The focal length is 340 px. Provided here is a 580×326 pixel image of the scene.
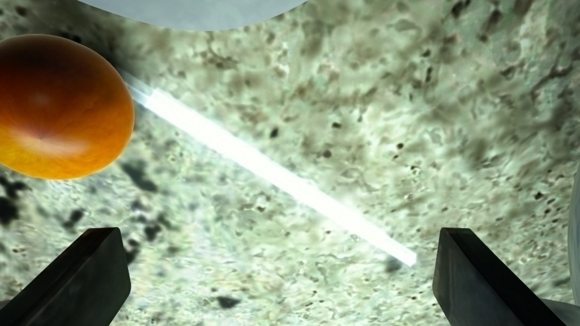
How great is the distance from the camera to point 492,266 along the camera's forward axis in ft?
0.243

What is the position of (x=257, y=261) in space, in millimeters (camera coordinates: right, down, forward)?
(-23, 71, 246)

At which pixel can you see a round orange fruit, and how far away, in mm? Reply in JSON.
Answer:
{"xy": [90, 101], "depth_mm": 133}

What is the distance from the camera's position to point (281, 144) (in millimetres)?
195

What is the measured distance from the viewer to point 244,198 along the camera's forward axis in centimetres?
21.4

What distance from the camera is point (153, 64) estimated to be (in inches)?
6.54

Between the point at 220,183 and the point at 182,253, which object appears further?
the point at 182,253

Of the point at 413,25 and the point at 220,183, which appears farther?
the point at 220,183

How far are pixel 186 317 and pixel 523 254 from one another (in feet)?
0.876

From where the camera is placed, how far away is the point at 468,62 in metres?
0.176

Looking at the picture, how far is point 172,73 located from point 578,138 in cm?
23.7

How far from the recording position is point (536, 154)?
21.0cm

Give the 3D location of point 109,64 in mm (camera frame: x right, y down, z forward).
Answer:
(-78, -42, 147)

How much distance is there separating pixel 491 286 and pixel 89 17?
18.0 cm

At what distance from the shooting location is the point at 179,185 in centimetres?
20.6

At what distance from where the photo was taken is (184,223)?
222 millimetres

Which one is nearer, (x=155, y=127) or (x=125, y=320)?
(x=155, y=127)
